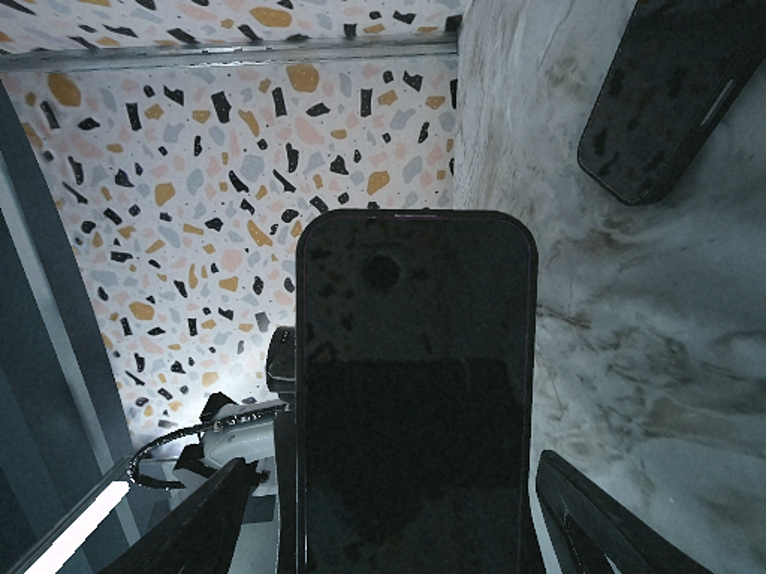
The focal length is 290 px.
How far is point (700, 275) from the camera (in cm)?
13.4
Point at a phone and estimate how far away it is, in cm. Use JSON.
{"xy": [430, 414], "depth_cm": 9.2}
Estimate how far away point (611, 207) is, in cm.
18.5
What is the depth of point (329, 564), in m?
0.10
